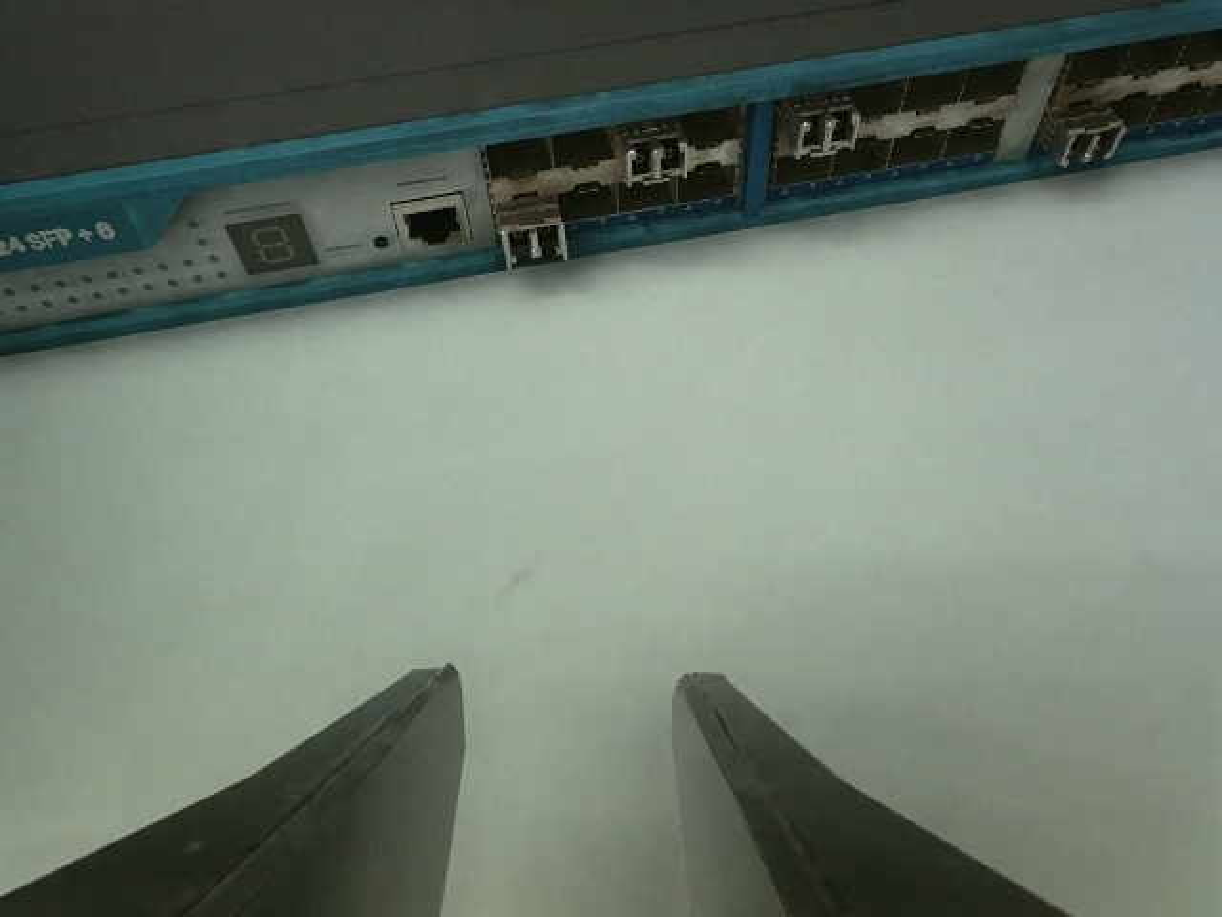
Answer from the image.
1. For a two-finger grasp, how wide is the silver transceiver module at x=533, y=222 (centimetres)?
About 1.4 cm
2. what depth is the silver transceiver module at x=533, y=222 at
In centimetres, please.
About 20.5 cm
